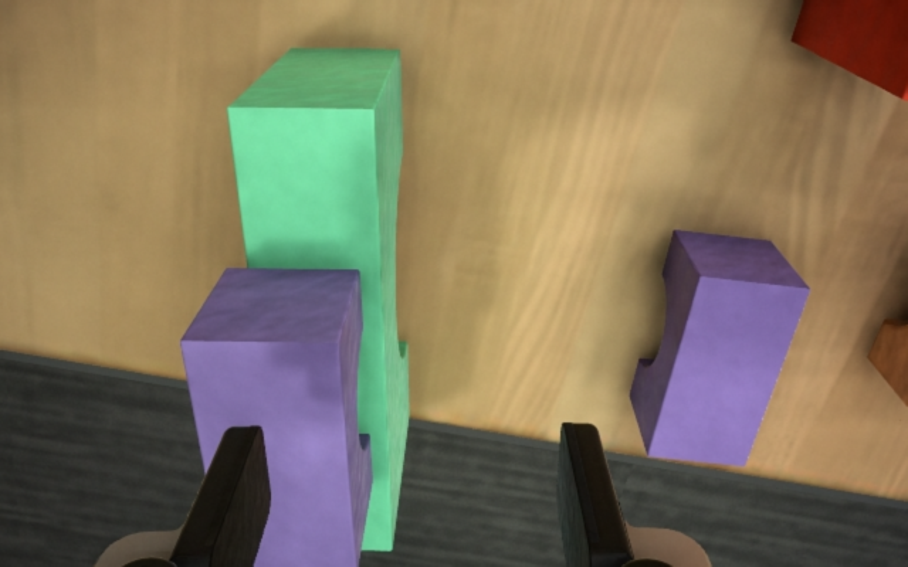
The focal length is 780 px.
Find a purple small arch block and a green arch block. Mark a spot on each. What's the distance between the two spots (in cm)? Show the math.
Purple small arch block: pixel (710, 294), depth ~ 25.4 cm
Green arch block: pixel (311, 102), depth ~ 19.6 cm
Gap in the image plane ~ 12.8 cm
Depth gap = 25.4 - 19.6 = 5.8 cm
Total distance = sqrt(gap in the image plane**2 + depth gap**2) = sqrt(12.8**2 + 5.8**2) = 14.1 cm
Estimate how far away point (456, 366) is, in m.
0.314
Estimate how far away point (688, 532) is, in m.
1.687
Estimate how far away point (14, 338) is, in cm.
31.2
